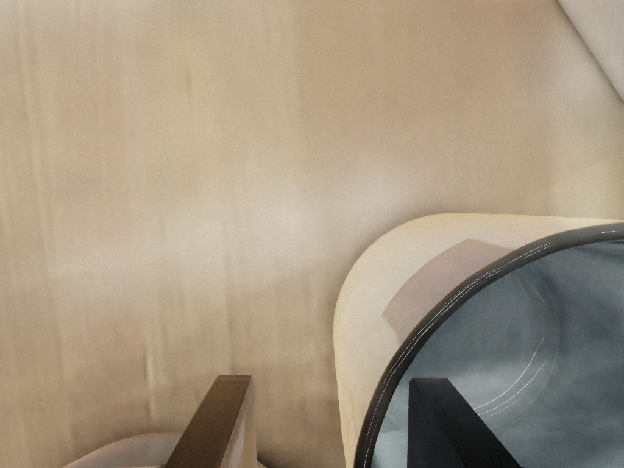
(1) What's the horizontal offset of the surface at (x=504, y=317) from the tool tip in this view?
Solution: 0.054m right
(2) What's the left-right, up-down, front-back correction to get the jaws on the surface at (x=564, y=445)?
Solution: 0.061m right, 0.022m down, 0.038m forward
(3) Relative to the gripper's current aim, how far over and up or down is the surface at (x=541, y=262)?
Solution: 0.061m right, 0.023m up
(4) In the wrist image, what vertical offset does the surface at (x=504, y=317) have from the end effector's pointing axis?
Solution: 0.005m up
